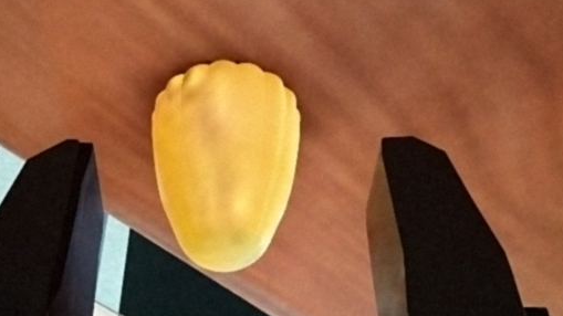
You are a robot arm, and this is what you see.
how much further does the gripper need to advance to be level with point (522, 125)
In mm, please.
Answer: ~22 millimeters
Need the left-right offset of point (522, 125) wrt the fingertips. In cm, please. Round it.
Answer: 6 centimeters to the right
